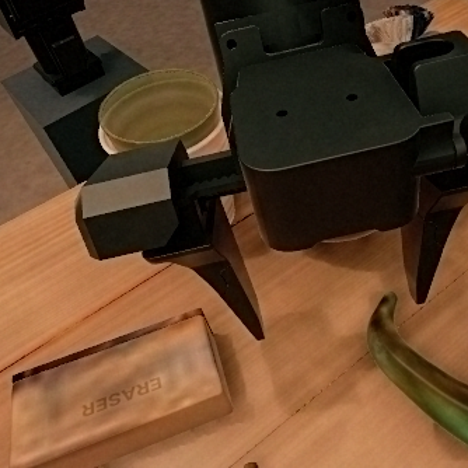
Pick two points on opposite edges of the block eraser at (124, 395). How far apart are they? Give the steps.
Real size ≈ 12.2 cm
Edge pixels: (10, 437), (219, 361)
Size in pixels = √((219 − 10)² + (437 − 361)²) = 222 px
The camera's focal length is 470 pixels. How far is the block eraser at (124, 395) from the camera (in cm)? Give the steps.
Distance = focal length × real size ÷ size in pixels = 470 × 12.2 ÷ 222 = 25.8 cm
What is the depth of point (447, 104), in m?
0.122
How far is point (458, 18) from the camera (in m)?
0.565
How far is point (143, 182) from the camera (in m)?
0.176
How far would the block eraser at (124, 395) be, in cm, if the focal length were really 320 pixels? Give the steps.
Distance = focal length × real size ÷ size in pixels = 320 × 12.2 ÷ 222 = 17.6 cm
